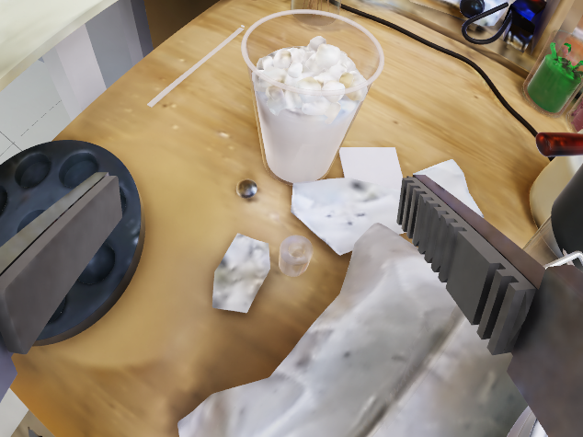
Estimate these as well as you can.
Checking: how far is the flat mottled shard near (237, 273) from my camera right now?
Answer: 0.290 m
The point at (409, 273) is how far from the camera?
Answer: 0.206 m
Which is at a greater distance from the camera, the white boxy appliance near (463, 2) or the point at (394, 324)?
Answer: The white boxy appliance near (463, 2)
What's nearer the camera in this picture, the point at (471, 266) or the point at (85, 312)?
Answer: The point at (471, 266)
